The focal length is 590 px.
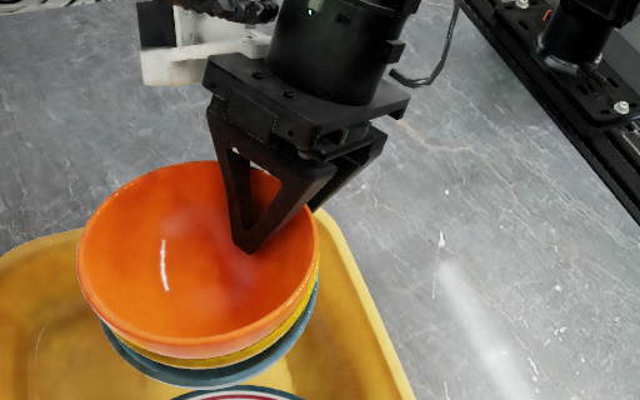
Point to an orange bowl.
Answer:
(150,243)

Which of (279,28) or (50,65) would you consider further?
(50,65)

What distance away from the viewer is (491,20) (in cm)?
71.7

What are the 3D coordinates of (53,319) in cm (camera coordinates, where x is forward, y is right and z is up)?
(43.4, -19.6, -8.8)

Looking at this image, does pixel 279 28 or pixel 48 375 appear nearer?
pixel 279 28

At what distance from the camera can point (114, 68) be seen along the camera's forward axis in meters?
0.609

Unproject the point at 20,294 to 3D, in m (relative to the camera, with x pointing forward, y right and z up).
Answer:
(0.404, -0.205, -0.064)

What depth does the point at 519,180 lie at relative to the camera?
0.568m

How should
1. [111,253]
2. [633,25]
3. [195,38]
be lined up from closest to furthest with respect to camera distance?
[111,253]
[195,38]
[633,25]

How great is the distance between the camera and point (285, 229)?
0.317 meters

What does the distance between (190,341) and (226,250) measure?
0.307ft

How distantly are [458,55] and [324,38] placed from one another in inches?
17.99

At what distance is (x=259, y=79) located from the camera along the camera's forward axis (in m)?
0.262

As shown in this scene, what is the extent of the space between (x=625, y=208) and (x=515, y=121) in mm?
136

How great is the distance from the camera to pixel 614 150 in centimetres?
60.2

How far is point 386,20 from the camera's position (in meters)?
0.256

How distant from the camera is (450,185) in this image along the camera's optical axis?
556 mm

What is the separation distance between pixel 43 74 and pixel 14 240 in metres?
0.200
